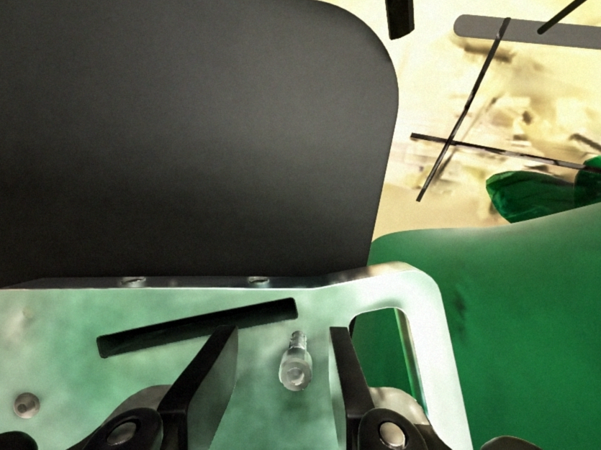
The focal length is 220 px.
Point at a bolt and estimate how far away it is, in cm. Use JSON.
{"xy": [292, 374], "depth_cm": 8.5}
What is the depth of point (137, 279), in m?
0.12
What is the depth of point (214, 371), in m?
0.06
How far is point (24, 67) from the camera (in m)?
0.12
